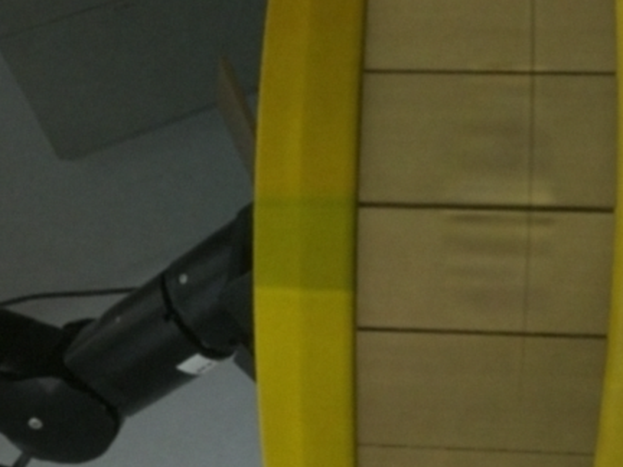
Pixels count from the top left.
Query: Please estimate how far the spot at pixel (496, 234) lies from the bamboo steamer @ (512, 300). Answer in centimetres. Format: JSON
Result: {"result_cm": 0.9}
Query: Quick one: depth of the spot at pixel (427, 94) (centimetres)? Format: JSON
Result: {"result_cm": 8.7}
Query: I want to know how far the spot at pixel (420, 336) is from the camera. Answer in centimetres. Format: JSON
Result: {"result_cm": 8.4}
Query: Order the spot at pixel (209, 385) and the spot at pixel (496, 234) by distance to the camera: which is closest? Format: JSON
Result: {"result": "spot at pixel (496, 234)"}
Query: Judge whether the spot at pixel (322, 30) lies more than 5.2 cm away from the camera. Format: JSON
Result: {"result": true}
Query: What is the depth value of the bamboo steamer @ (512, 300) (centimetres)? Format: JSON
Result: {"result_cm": 8.1}
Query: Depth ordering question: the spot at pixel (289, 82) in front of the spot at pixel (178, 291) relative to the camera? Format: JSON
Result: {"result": true}
